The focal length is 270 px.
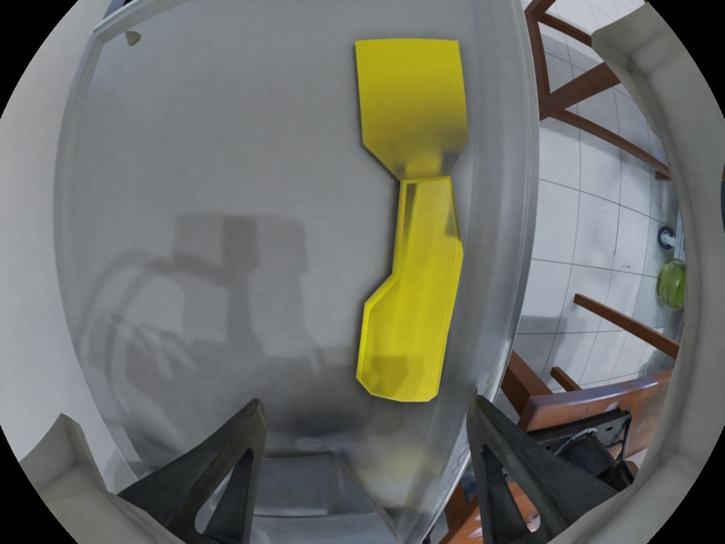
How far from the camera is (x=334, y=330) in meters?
0.146

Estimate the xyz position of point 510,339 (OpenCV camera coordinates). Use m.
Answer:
(0.084, 0.038, 0.136)

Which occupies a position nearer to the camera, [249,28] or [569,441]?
[249,28]

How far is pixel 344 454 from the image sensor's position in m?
0.168

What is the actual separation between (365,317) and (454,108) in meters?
0.116

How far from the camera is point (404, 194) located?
0.120 m

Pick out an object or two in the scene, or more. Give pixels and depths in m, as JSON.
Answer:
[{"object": "yellow spatula", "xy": [418, 306], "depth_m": 0.131}]

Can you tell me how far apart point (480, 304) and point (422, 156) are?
3.19 inches

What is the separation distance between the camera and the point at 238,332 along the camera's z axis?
14.9 cm

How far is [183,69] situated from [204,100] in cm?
3.9

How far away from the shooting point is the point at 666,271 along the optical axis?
0.784 m

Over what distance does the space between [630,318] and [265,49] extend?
1.106 m

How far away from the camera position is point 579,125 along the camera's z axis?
63.3 cm

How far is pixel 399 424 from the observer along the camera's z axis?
0.522 ft

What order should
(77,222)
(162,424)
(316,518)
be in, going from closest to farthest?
(316,518) < (77,222) < (162,424)

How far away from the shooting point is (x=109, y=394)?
176 mm

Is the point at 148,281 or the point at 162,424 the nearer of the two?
the point at 148,281

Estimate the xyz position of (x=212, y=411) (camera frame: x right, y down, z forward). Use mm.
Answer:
(-114, 105, 165)
